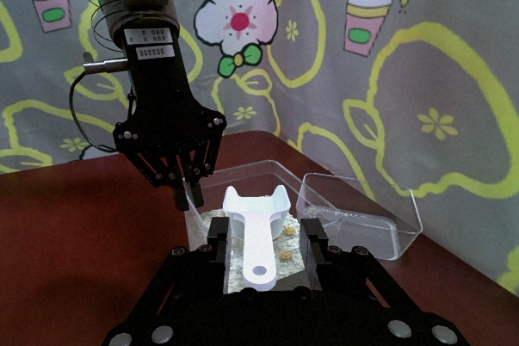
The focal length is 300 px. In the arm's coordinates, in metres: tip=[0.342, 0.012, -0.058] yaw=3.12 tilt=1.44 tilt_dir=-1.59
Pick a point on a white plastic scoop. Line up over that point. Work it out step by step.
White plastic scoop: at (254, 212)
Spot straight below the gripper: (262, 276)
Offset right in the image ≈ -0.002 m
Offset up in the image ≈ 0.066 m
Image right, in the arm's axes = (cos(yaw), sin(yaw)) = (cos(3.12), sin(3.12)) = (-1.000, 0.022)
Image up, in the arm's axes = (-sin(yaw), cos(yaw)) = (-0.022, -1.000)
Move = offset right × image right + offset up × image up = -0.002 × (-1.000, 0.022) + 0.066 × (-0.022, -1.000) = (0.001, -0.066) m
Goal = tip + move = (0.342, 0.012) + (0.001, -0.066) = (0.343, -0.054) m
Length of the move = √(0.001² + (-0.066)²) = 0.066 m
Already lined up (within 0.02 m)? 0.066 ≥ 0.02, so no
